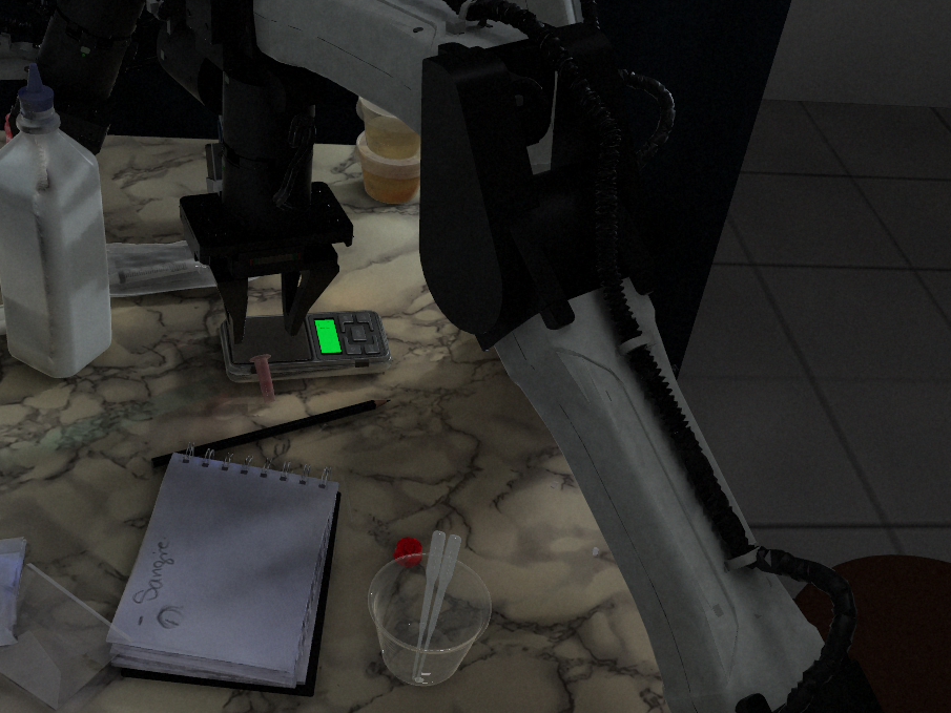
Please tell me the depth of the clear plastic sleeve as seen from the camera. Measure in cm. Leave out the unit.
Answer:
71.1
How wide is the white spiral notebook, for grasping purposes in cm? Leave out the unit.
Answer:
11.6
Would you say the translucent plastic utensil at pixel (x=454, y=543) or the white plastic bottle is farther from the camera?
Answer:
white plastic bottle
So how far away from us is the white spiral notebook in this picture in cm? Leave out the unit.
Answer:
75.6
